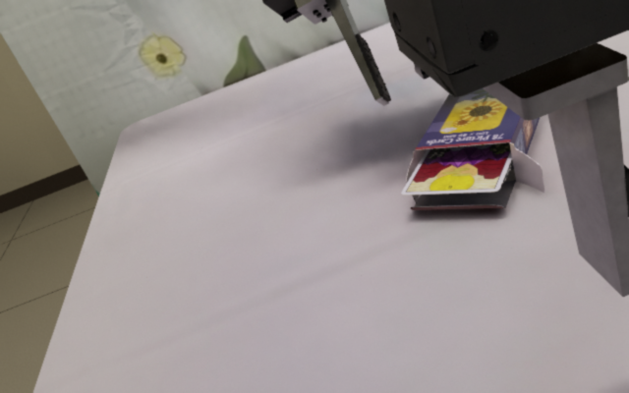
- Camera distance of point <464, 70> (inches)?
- 5.4 inches
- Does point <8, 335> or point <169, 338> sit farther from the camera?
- Point <8, 335>
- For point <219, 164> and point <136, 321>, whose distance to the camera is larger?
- Point <219, 164>
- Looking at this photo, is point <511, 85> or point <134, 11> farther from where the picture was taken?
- Point <134, 11>
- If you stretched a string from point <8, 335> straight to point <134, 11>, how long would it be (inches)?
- 62.9 inches
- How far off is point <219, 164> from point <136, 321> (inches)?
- 8.0 inches
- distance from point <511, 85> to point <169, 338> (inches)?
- 10.4 inches
